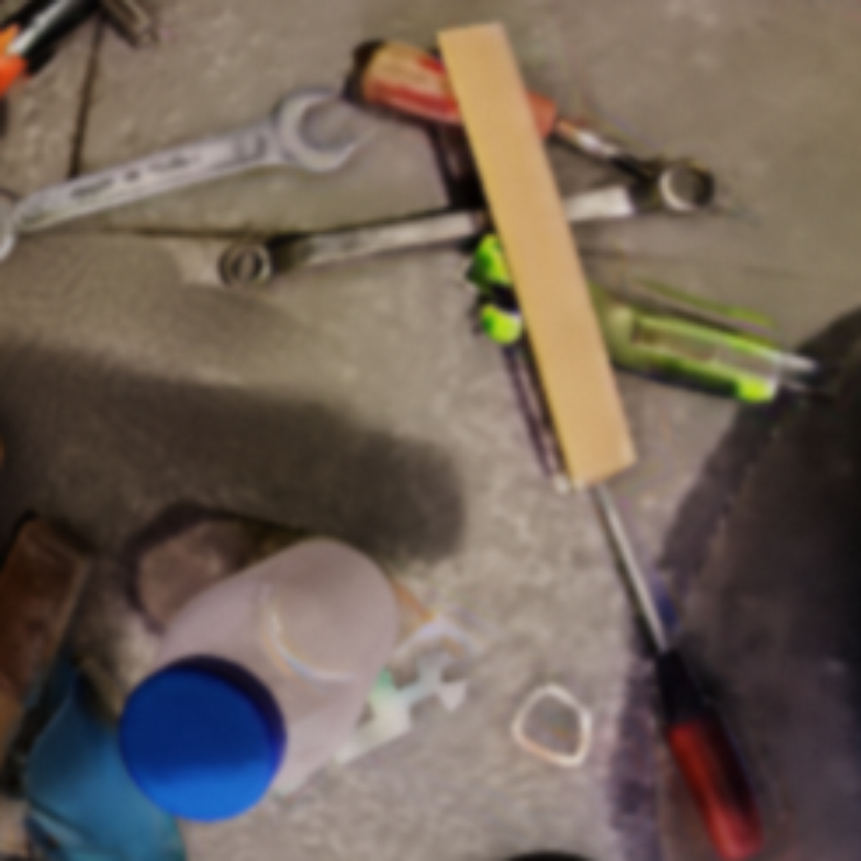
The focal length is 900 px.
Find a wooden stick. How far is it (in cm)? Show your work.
Location: (593, 425)
Endpoints: (471, 28), (606, 479)
Apparent size = √((606 − 471)² + (479 − 28)²) = 471 px
Physical size ≈ 19.4 cm
Depth = focal length × physical size ÷ apparent size = 900 × 19.4 ÷ 471 = 37.1 cm
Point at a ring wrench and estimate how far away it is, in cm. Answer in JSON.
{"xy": [425, 236], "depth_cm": 37.3}
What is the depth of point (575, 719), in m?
0.370
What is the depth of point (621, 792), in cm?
36.7
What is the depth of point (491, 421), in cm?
37.9
